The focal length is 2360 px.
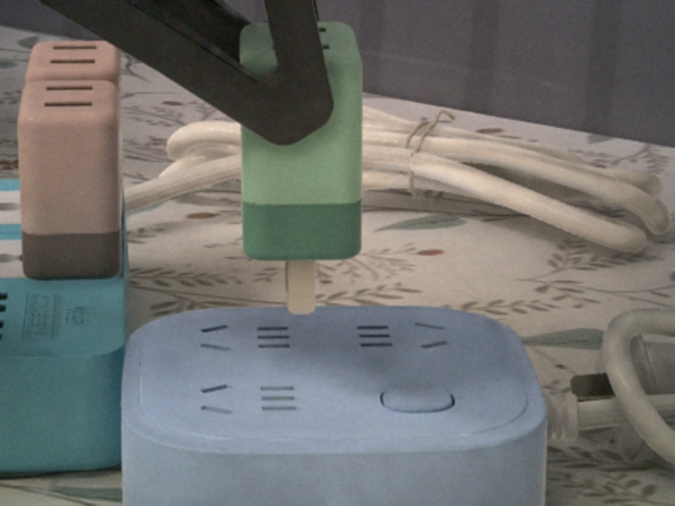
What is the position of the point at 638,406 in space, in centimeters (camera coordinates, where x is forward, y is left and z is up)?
(56.3, -7.2, -3.7)

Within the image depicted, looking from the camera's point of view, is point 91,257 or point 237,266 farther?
point 237,266

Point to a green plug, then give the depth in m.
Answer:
[280, 191], 0.508 m

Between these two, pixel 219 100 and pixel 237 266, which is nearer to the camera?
pixel 219 100

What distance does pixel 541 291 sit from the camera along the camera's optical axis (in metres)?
0.715

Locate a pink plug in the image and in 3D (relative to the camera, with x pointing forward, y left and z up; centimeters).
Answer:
(75, 231), at (61.7, 6.9, 0.6)

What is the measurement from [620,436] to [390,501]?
9.5 cm

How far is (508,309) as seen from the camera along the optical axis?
2.295 feet

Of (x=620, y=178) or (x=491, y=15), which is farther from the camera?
(x=491, y=15)

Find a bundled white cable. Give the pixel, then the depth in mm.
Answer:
(521, 165), 758 mm

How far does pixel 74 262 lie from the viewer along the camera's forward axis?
0.620 metres

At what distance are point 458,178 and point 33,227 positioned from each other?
7.54 inches

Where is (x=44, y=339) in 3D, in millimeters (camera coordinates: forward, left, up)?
(578, 72, -21)

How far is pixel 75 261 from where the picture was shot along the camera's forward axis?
62.0 centimetres

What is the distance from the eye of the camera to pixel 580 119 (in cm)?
95.1

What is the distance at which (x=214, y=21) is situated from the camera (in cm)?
53.6

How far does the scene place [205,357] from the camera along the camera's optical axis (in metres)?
0.567

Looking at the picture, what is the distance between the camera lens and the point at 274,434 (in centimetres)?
52.0

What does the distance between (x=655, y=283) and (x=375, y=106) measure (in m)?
0.235

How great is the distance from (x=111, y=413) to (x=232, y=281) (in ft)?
0.504
